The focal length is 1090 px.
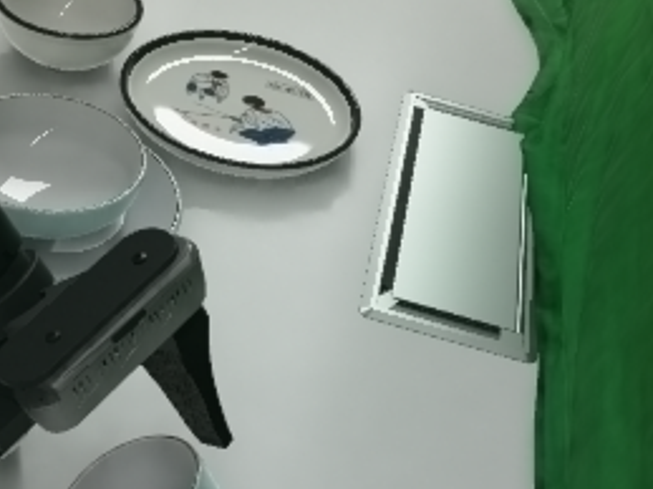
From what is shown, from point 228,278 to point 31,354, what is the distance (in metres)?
0.35

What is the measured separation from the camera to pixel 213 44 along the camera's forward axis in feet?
2.98

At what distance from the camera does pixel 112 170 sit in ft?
2.42

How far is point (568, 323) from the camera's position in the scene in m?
0.71

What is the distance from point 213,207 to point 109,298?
1.287 feet

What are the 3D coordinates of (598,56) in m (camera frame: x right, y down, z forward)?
(0.208, -0.143, 0.876)

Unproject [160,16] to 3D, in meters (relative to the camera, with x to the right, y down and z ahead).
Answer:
(-0.146, -0.197, 0.958)

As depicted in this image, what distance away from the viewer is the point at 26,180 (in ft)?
2.38

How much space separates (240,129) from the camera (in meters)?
0.83

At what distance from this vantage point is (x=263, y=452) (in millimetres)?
607

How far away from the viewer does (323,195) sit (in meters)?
0.81

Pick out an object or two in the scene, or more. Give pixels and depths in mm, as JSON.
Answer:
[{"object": "white plate", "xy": [276, 84], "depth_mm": 893}, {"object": "white bowl", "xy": [64, 3], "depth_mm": 888}, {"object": "metal hatch", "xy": [447, 160], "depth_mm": 879}]

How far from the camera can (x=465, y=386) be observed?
68.7 centimetres
